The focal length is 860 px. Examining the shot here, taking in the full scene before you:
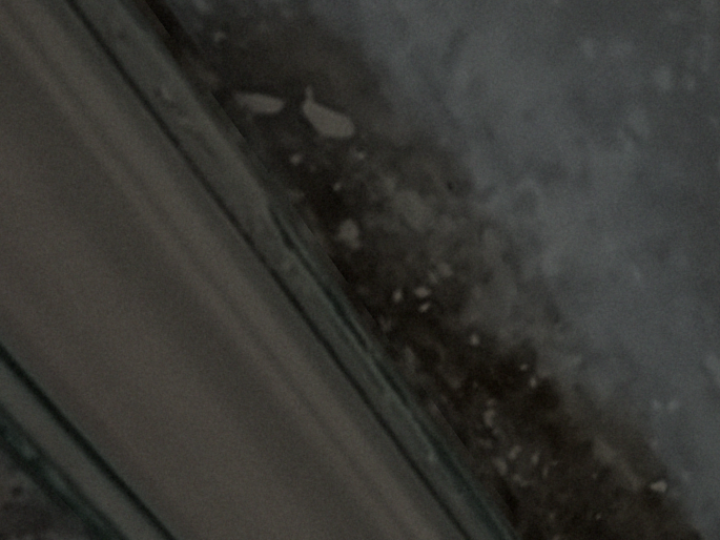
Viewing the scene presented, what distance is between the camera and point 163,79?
282mm

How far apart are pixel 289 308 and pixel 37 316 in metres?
0.085

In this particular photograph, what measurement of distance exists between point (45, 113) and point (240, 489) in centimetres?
13.5

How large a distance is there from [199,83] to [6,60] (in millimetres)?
61

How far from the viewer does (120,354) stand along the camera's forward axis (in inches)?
10.57

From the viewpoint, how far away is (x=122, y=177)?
27.0cm

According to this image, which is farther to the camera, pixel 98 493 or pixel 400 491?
pixel 400 491

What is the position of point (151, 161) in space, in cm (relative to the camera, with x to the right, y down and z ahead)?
(-6.7, -3.5, 27.7)

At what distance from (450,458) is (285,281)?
10.1 centimetres

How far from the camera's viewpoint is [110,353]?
26.8 cm

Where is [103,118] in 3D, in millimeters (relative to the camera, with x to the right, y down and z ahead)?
(-80, -47, 268)

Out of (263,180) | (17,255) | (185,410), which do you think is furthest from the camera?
(263,180)

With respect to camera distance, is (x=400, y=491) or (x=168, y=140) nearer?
(x=168, y=140)

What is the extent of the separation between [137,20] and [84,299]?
0.301 feet

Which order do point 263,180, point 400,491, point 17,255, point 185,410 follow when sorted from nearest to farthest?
1. point 17,255
2. point 185,410
3. point 263,180
4. point 400,491

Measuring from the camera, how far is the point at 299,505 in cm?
29.8

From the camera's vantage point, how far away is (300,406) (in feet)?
0.990

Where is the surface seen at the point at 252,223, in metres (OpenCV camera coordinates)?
(-0.037, -0.016, 0.298)

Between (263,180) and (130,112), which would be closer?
(130,112)

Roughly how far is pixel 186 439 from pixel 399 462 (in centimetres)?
8.7

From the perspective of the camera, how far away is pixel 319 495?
0.303 metres

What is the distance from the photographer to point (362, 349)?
320 millimetres

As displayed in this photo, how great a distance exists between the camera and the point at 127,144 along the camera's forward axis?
27.2cm
